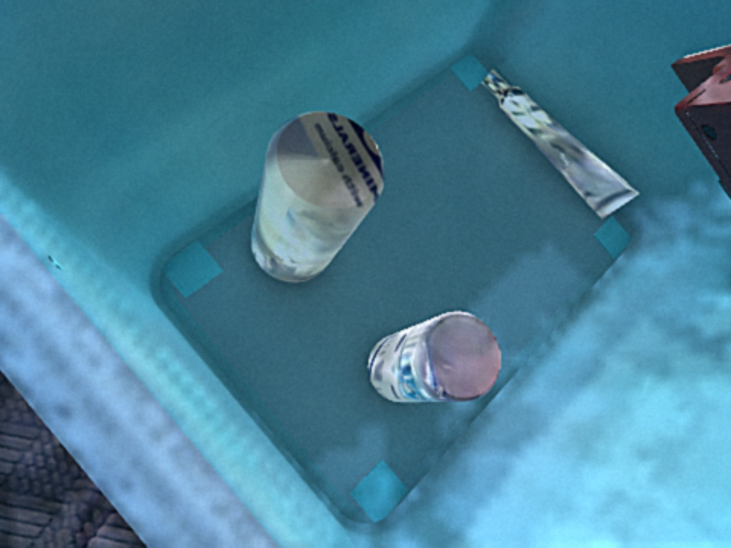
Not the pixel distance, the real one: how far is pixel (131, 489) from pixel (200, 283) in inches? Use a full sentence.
As the crow flies, pixel (131, 489) to pixel (200, 283) is 7.1 in.
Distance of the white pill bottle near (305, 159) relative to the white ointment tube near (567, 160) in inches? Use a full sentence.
The distance of the white ointment tube near (567, 160) from the white pill bottle near (305, 159) is about 8.0 in.
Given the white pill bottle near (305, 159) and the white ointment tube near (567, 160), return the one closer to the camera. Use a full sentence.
Of the white ointment tube near (567, 160) and the white pill bottle near (305, 159), the one nearer the lens is the white pill bottle.
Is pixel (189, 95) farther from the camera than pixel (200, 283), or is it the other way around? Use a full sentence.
Between pixel (189, 95) and pixel (200, 283), the object deeper in the scene is pixel (200, 283).
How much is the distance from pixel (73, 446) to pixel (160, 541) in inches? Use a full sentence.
Measured point to point, pixel (73, 446) and pixel (160, 541) are 0.7 in apart.
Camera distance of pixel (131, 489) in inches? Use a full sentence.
The depth of pixel (131, 489) is 2.4 in.
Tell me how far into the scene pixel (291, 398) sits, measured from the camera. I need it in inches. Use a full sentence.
Along the camera's viewing axis, pixel (291, 398) is 9.2 in out.
